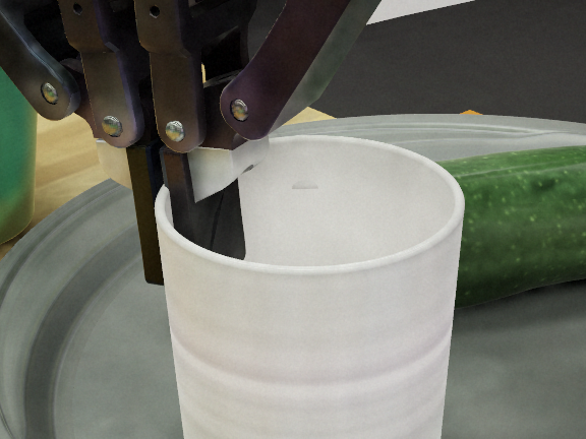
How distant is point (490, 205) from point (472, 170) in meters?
0.01

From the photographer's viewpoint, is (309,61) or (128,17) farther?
(128,17)

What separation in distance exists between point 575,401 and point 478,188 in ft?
0.24

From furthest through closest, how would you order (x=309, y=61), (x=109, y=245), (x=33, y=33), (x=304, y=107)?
1. (x=109, y=245)
2. (x=33, y=33)
3. (x=304, y=107)
4. (x=309, y=61)

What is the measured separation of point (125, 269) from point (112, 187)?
4.6cm

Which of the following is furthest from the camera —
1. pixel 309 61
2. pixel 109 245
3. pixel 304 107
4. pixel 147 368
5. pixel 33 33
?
pixel 109 245

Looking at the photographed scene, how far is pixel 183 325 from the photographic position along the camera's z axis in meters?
0.35

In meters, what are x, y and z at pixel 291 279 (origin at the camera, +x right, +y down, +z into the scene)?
(0.000, 0.013, 0.324)

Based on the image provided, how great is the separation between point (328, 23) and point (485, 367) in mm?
168

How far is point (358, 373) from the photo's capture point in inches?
13.29

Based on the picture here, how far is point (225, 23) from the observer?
349 mm

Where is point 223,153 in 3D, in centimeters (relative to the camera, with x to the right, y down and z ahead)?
(-1.6, -1.5, 35.2)

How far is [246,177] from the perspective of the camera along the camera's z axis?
0.39 metres

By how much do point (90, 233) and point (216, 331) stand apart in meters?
0.18

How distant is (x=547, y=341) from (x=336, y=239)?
102 millimetres

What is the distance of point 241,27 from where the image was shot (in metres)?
0.36

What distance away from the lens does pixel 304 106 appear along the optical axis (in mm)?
350

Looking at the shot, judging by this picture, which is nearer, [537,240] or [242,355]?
[242,355]

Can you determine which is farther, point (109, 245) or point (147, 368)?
point (109, 245)

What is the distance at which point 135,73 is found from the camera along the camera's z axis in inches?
13.96

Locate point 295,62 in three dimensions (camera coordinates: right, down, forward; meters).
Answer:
(0.001, -0.034, 0.325)

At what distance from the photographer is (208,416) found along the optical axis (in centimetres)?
35.5

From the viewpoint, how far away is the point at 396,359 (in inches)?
13.41
